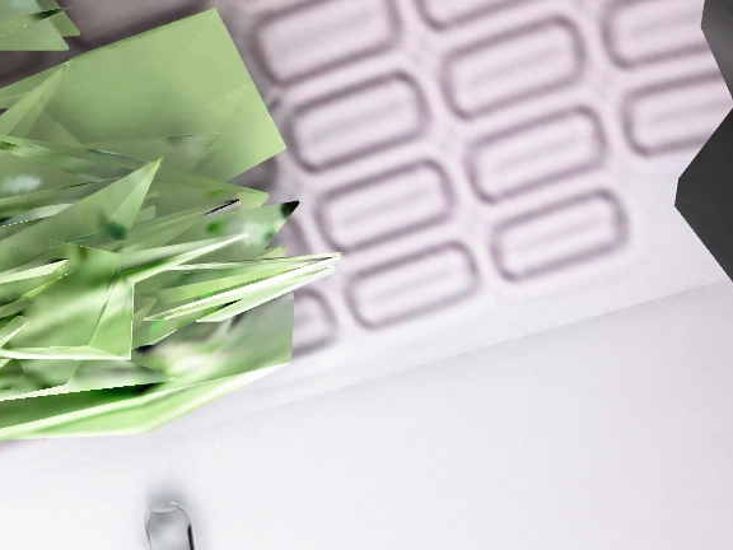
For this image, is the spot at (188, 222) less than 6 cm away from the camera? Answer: no
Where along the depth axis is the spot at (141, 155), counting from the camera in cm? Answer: 15
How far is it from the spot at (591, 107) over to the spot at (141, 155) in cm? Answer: 7
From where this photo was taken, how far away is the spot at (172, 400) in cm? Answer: 16
